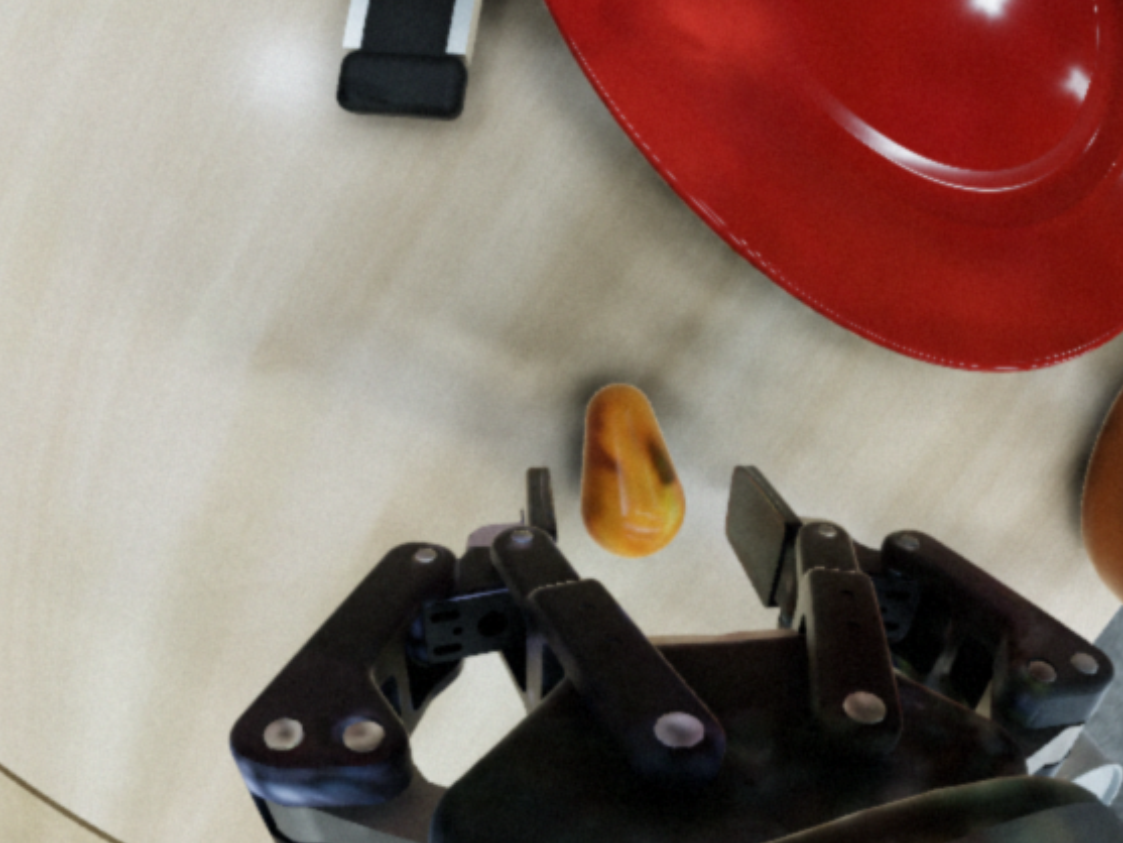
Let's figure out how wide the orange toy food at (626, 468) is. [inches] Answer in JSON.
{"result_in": 1.0}
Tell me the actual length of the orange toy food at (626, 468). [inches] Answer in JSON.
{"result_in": 1.7}
